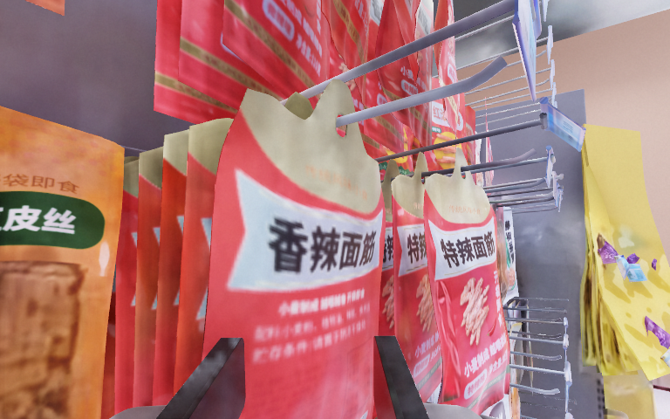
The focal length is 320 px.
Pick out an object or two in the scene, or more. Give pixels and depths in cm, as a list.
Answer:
- yellow packaging [618, 187]: 101.2 cm

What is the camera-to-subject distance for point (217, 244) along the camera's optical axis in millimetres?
132

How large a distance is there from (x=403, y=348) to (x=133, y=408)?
266mm

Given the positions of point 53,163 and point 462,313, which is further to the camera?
point 462,313

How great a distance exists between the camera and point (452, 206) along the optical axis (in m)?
0.319

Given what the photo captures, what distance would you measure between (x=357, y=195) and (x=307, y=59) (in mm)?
154

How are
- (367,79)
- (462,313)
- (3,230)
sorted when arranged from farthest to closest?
(367,79) → (462,313) → (3,230)

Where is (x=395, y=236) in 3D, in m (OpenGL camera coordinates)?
(0.056, -0.025, -0.296)

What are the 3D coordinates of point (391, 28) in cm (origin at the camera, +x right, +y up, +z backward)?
(6.2, 19.8, -35.2)

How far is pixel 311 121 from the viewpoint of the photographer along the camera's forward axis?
0.186 meters

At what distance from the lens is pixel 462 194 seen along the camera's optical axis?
335 mm

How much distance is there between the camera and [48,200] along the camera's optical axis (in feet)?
0.559

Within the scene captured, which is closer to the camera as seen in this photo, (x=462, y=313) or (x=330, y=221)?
(x=330, y=221)

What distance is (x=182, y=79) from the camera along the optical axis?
0.780 feet

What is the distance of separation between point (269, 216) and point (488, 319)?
275mm

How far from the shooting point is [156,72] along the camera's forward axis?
276 millimetres

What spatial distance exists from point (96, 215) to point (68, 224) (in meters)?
0.014

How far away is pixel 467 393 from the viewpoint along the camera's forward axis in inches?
11.10
